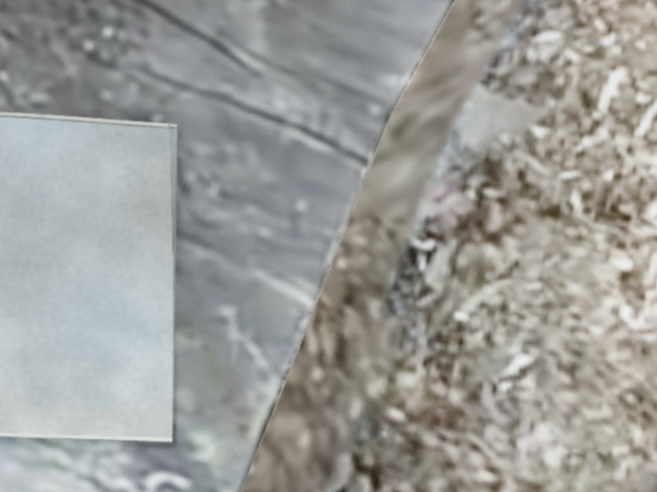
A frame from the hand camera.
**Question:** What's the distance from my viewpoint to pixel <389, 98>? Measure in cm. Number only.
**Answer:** 19.8

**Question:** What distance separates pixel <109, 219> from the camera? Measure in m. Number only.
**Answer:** 0.199

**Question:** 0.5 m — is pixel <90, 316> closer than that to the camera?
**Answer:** Yes.

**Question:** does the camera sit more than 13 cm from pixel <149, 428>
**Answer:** Yes.

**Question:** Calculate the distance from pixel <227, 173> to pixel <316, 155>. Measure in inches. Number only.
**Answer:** 0.8

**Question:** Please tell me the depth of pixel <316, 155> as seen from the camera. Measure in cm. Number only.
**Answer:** 19.9

